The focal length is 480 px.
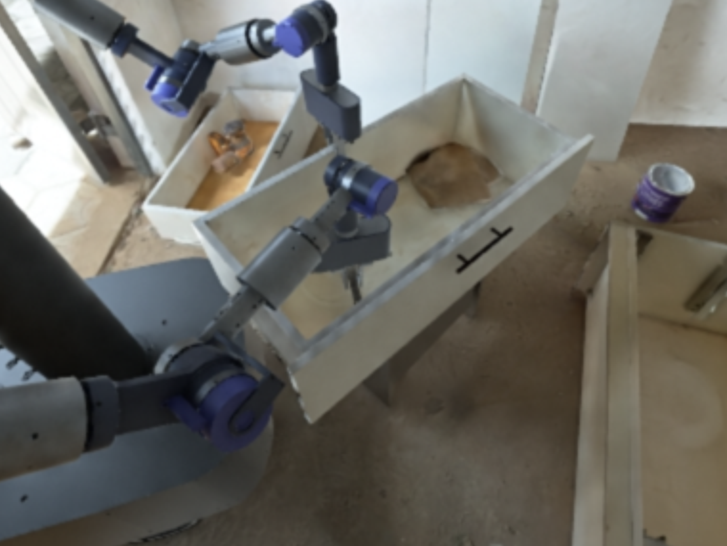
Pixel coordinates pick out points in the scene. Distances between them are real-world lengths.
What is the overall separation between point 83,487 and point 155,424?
0.632 metres

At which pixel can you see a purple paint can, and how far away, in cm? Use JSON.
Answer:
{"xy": [662, 182], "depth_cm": 187.0}

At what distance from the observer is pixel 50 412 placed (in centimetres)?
46.5

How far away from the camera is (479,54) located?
72.26 inches

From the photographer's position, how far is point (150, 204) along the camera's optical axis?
5.907 ft

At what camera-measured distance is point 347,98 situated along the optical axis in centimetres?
90.5

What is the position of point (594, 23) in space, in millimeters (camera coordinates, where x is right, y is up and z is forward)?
(894, 962, 1660)

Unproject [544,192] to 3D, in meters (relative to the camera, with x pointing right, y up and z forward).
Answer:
(0.415, 0.188, 1.023)

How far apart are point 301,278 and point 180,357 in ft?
0.572

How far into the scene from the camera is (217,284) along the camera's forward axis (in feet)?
4.275

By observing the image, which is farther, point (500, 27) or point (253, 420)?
point (500, 27)

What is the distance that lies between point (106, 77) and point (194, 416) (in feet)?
5.350

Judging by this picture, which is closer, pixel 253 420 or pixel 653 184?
pixel 253 420

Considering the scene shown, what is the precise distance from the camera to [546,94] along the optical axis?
187.6 centimetres

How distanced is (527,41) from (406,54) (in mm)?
488

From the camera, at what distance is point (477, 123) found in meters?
1.238

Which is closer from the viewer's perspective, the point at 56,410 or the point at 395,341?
the point at 56,410

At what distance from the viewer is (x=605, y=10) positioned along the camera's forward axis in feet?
5.321
